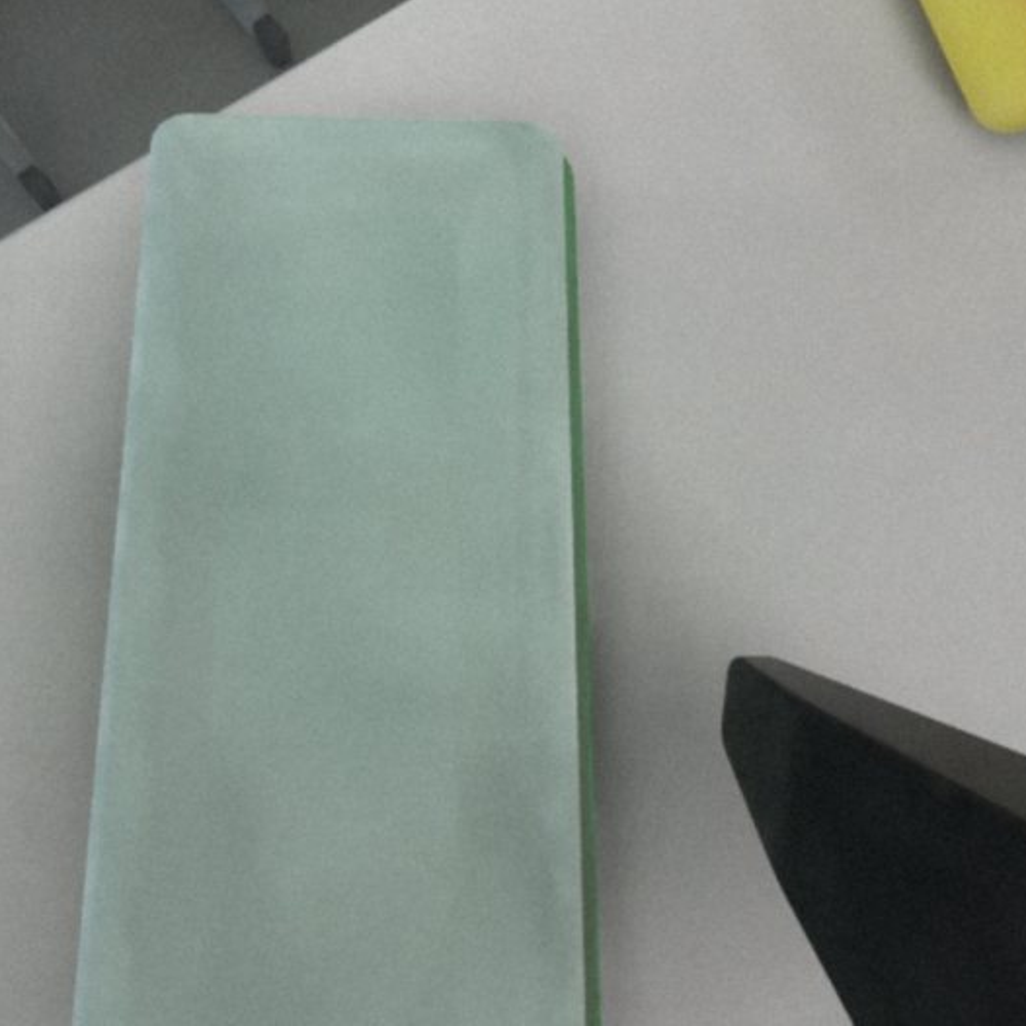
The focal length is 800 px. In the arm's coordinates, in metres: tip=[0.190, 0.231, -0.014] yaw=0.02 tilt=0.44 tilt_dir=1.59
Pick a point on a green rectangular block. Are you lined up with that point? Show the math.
Green rectangular block: pixel (352, 829)
Going straight down, the gripper lands at: (331, 692)
Error right in the picture ≈ 0.003 m
Error up in the picture ≈ -0.016 m
Picture right, in the arm's axes = (cos(yaw), sin(yaw)) = (cos(0.02), sin(0.02)) = (1.000, 0.020)
Picture up, in the arm's axes = (-sin(yaw), cos(yaw)) = (-0.020, 1.000)
Move = error right * picture right + error up * picture up = 0.003 * (1.000, 0.020) + (-0.016) * (-0.020, 1.000) = (0.003, -0.016) m
New position = tip + move = (0.190, 0.231) + (0.003, -0.016) = (0.193, 0.215) m
Distance to move = sqrt(0.003^2 + (-0.016)^2) = 0.016 m
Lined up (within 0.02 m)? 0.016 < 0.02, so yes
